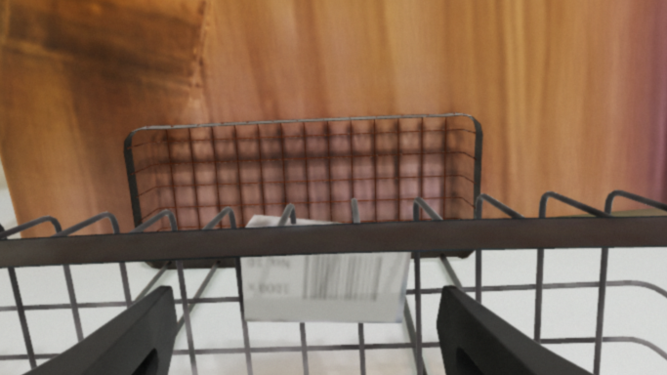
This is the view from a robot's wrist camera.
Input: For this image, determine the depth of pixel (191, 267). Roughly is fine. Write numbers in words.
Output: Thirty-eight centimetres.
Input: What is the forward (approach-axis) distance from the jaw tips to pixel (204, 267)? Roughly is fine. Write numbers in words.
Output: Twenty-two centimetres.
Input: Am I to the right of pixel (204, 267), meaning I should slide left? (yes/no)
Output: Yes.
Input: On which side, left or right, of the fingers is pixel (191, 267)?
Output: Left.
